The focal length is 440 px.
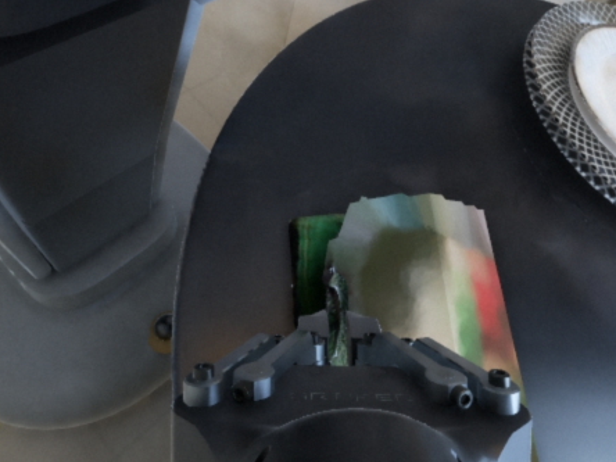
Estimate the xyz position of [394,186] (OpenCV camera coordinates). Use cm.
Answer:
(6.5, -3.4, 32.5)

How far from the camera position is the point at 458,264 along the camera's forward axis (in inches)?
10.82

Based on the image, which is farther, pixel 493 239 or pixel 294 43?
pixel 294 43

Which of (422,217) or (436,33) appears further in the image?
(436,33)

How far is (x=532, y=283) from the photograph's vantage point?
12.73 inches

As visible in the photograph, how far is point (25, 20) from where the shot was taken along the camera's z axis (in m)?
0.208

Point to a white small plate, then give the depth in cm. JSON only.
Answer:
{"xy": [606, 60], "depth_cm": 41.1}

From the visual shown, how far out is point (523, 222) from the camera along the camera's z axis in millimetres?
344

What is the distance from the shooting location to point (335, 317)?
0.225m

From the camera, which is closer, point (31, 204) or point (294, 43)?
point (294, 43)

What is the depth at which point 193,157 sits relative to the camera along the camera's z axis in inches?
33.70

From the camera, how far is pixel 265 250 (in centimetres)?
28.1

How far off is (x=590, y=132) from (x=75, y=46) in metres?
0.393

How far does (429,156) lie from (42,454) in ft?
2.930

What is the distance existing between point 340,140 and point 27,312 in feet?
1.958

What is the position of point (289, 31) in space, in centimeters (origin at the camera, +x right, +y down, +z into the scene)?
(-6.0, -66.5, 141.1)

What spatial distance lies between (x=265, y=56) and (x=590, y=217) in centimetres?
117.6

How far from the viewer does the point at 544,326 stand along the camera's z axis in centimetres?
31.2
